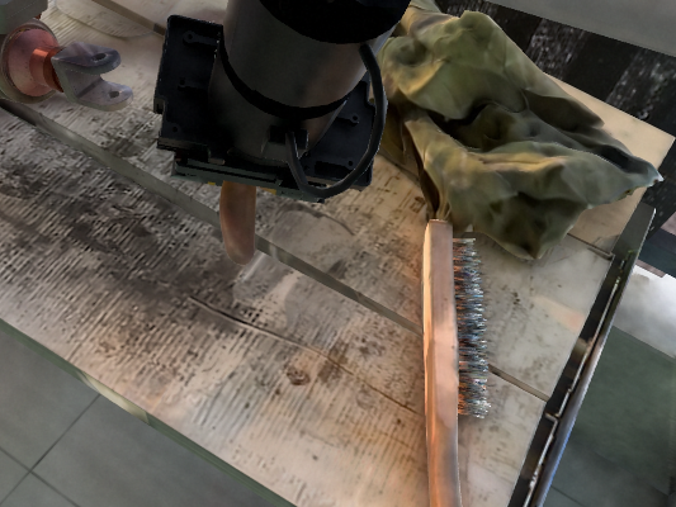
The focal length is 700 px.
How far back from the lens is the brown handled knife at (x=234, y=202)? About 0.38 m
Distance of the wooden wire brush at (x=434, y=259) from the lens? About 0.47 m
From the wooden wire brush at (x=434, y=259), how far is the brown handled knife at (x=234, y=202)? About 0.15 m
Could you check which is nearer to the camera, the point at (x=421, y=17) or the point at (x=180, y=77)? The point at (x=180, y=77)
How far apart, point to point, are the point at (x=476, y=29) and the point at (x=230, y=155)? About 0.25 m
What's the camera depth reading for the point at (x=476, y=303)? About 0.47 m
how far away is the point at (x=641, y=448) from the camera in this shot About 1.02 m
What distance separates the point at (x=447, y=270) from the camera? About 0.47 m
